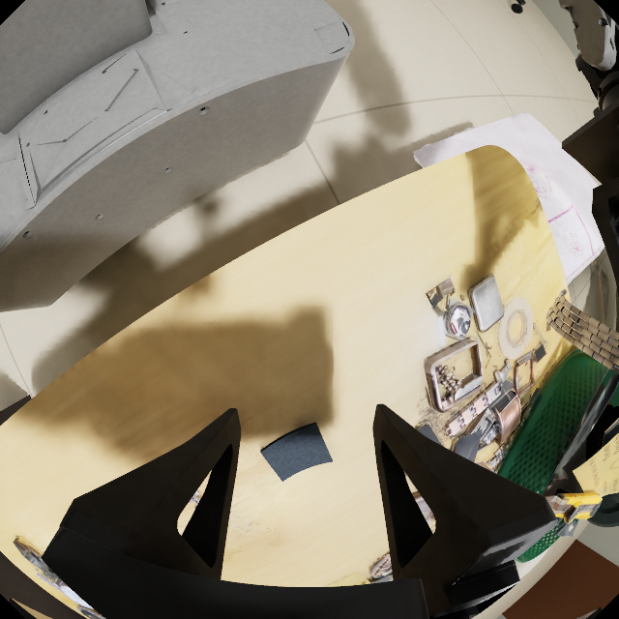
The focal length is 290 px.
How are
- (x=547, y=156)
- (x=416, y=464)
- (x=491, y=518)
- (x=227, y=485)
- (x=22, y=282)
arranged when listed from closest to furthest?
(x=491, y=518) < (x=416, y=464) < (x=227, y=485) < (x=22, y=282) < (x=547, y=156)

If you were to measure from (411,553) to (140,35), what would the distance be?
36.4cm

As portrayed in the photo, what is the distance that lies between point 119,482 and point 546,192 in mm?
562

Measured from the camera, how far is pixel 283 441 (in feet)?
0.500

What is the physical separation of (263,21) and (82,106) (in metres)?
0.167

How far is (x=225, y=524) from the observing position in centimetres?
8.2

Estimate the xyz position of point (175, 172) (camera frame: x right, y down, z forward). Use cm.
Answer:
(-13.0, -13.3, 24.0)

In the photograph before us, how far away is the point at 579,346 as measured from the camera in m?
0.090

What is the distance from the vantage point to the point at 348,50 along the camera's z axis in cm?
18.1

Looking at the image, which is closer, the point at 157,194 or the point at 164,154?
the point at 164,154

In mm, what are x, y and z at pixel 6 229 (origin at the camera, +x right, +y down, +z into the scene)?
(-236, -62, 130)

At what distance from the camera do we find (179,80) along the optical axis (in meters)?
0.155

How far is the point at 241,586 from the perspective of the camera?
1.15 inches

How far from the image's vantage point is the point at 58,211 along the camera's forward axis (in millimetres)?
157

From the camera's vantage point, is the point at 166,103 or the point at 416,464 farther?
the point at 166,103

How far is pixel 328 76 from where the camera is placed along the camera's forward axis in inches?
8.13

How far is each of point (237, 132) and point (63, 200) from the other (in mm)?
168

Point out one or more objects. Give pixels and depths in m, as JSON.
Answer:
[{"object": "metal watch band", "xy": [554, 314], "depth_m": 0.108}, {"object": "copper rectangular watch case", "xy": [511, 407], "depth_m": 0.186}, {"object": "translucent flat ring", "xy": [502, 323], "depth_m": 0.185}, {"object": "dark blue-grey square", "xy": [287, 448], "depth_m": 0.153}, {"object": "yellow utility knife", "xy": [574, 501], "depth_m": 0.148}, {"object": "square watch case", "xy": [458, 396], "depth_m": 0.172}]
